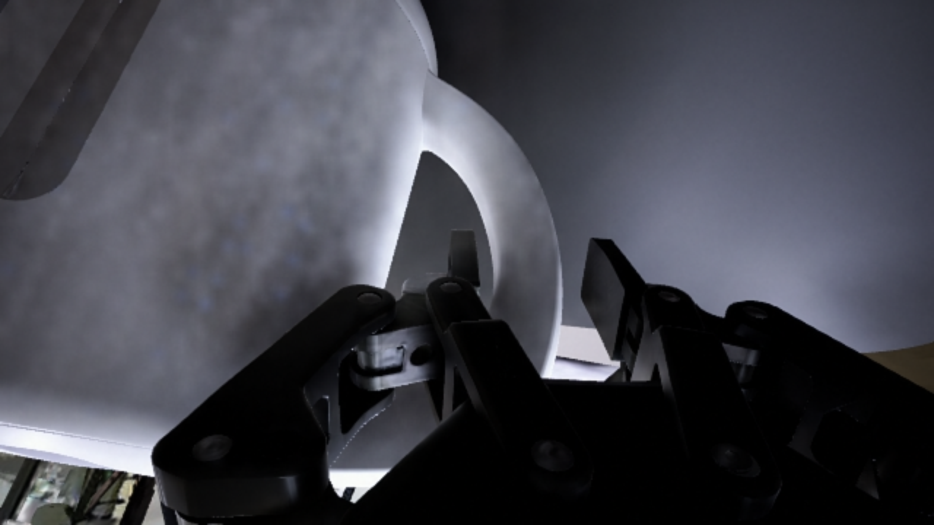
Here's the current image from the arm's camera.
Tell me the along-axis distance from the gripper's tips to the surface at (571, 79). approximately 6 centimeters
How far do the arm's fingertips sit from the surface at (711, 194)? approximately 14 centimeters
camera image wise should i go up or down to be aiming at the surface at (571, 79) up
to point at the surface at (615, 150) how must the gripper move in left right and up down right by 5 centimeters; up by 1 centimeter
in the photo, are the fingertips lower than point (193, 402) no
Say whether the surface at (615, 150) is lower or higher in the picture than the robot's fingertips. higher
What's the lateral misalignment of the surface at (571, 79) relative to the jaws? right by 2 centimeters
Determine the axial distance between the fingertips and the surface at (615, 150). approximately 8 centimeters
